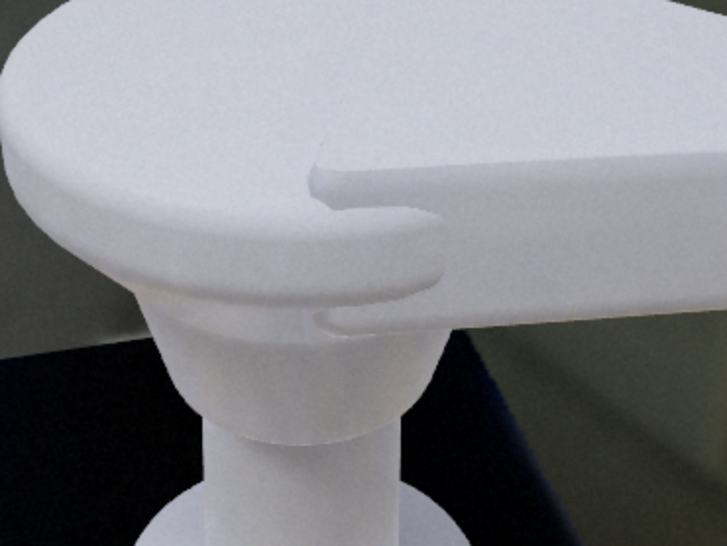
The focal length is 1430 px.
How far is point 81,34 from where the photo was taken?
0.196ft

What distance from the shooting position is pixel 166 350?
6.2 centimetres

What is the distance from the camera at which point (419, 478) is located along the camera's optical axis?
315 mm

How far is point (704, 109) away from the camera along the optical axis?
5.3cm

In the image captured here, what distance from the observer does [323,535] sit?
0.219 feet

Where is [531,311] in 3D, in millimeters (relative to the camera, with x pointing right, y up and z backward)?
(6, -1, -53)

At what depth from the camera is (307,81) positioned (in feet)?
0.181

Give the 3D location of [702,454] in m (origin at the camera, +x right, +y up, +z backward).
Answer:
(0.040, -0.022, -0.171)

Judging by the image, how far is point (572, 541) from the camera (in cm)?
22.0

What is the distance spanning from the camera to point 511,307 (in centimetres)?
5.3

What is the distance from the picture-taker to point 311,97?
0.178ft

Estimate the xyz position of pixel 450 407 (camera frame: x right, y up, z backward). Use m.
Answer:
(0.017, -0.026, -0.281)

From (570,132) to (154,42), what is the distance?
0.018 meters

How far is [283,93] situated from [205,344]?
0.43 inches
